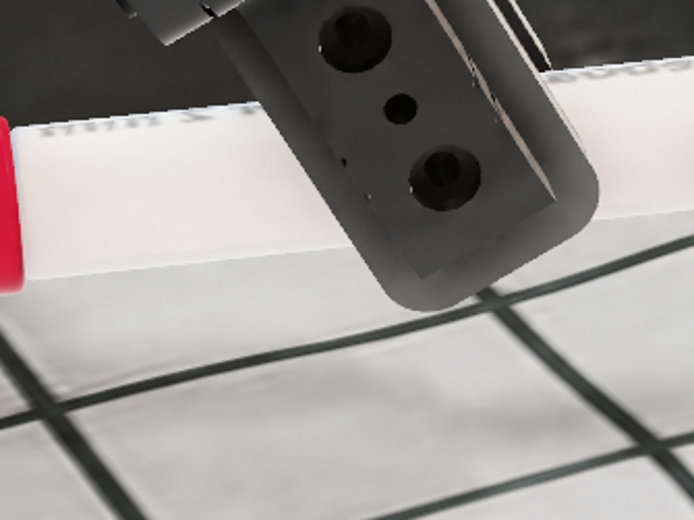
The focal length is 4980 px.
If I'm looking through this camera, how far away is point <429, 168>? Give it in millimetres. Digits only.
=> 445
Tell me how far into the scene point <572, 13> sits, measured from the camera. Give it in millimetres. Digits only.
=> 533
Find the distance between point <554, 27> and the camera. Give it in millimetres. Digits only.
=> 533
How far away from the viewer does point <85, 19> sit? Give it in millimetres. Digits only.
=> 513
